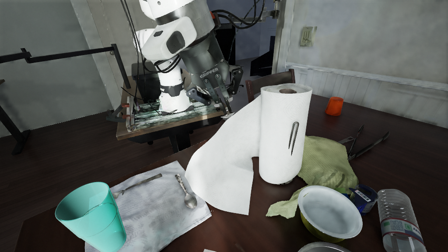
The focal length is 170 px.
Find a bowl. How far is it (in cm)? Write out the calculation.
Pixel: (334, 217)
Opposite edges: (302, 220), (353, 204)
Apparent span = √((353 − 302)² + (220 − 204)²) = 53 px
True span ≈ 13.0 cm
Distance from the camera = focal length × true span ÷ apparent span = 170 × 13.0 ÷ 53 = 41.7 cm
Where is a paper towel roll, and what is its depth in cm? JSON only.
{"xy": [233, 171], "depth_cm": 56.5}
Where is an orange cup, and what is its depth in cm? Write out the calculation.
Pixel: (335, 103)
Opposite edges: (332, 115), (336, 96)
Apparent span = √((336 − 332)² + (115 − 96)²) = 19 px
True span ≈ 10.3 cm
Distance from the camera = focal length × true span ÷ apparent span = 170 × 10.3 ÷ 19 = 92.2 cm
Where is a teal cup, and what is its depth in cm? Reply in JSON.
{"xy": [91, 212], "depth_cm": 30.6}
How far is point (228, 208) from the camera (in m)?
0.48
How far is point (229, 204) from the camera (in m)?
0.49
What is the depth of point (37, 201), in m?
1.42
